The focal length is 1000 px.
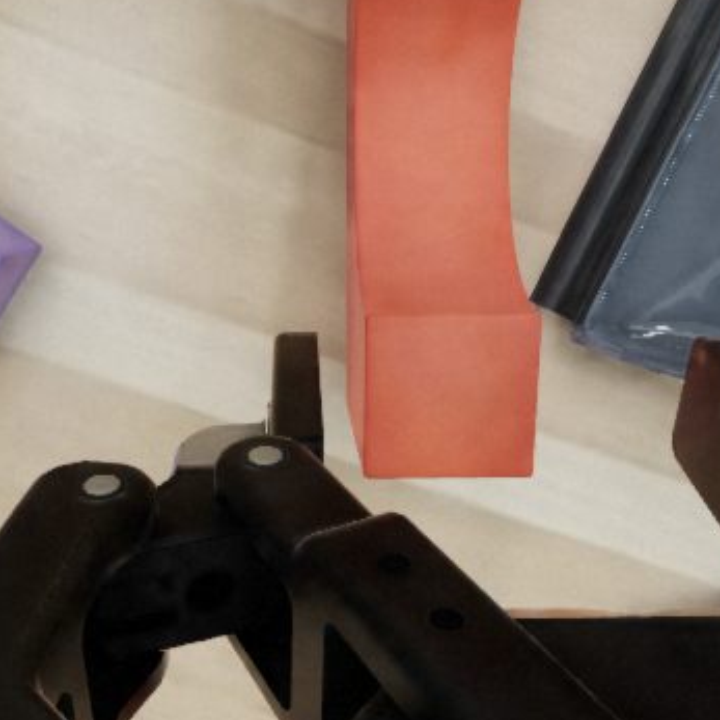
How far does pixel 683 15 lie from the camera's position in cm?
26.8

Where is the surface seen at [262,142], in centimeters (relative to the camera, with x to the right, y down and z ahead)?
(-2.6, -5.7, 27.0)

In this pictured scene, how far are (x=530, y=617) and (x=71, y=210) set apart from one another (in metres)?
0.208

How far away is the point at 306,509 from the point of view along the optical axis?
10.6cm

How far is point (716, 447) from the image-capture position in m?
0.152

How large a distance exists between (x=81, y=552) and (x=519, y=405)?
0.126 meters

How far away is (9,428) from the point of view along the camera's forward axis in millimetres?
279

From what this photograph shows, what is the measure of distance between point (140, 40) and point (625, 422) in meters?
0.167

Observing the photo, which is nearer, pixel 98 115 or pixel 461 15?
pixel 461 15

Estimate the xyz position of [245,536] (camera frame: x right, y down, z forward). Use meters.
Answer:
(-0.013, 0.020, 0.113)

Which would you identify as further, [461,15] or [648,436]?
[648,436]

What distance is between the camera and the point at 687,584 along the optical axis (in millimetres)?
299

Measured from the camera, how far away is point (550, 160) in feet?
0.904

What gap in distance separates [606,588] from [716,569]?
3.4cm

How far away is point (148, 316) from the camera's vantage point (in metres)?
0.276

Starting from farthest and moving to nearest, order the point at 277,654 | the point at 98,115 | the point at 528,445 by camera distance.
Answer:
1. the point at 98,115
2. the point at 528,445
3. the point at 277,654

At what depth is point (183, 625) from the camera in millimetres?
114
